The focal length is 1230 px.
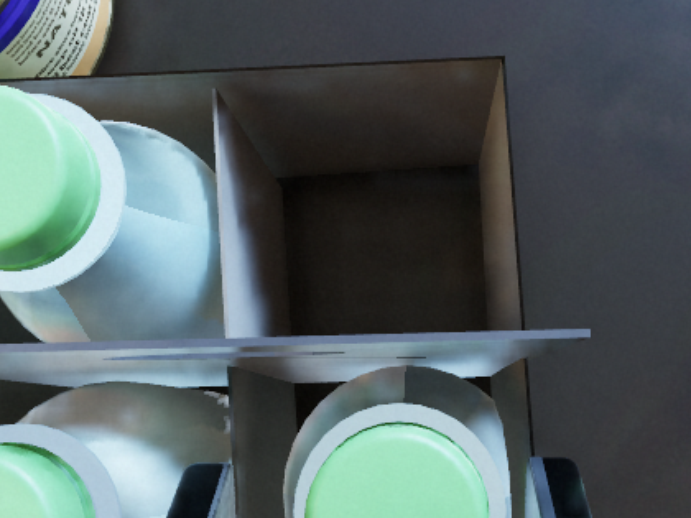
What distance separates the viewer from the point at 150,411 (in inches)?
9.08

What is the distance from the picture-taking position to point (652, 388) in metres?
0.33

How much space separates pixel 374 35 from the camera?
34.6 centimetres

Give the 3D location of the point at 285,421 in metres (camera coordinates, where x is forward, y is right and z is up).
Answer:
(0.307, -0.015, -0.040)

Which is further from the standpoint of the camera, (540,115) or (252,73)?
(540,115)

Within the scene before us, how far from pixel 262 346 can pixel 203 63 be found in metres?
0.19

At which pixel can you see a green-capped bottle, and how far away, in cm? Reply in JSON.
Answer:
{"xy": [357, 492], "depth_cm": 16.7}

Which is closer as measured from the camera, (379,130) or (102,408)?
(102,408)

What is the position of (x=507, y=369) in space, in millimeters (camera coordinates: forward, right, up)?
(260, 34, -23)

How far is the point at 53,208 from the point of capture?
0.18 metres

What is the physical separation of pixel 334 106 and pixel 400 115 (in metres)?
0.02

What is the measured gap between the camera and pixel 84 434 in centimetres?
21.3

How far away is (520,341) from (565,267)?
0.16 metres

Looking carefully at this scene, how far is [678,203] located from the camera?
334 millimetres

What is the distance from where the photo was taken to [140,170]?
22.1 cm

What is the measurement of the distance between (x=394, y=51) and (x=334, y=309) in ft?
0.25

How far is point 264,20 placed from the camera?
0.35 m

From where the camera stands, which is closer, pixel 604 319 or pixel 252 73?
pixel 252 73
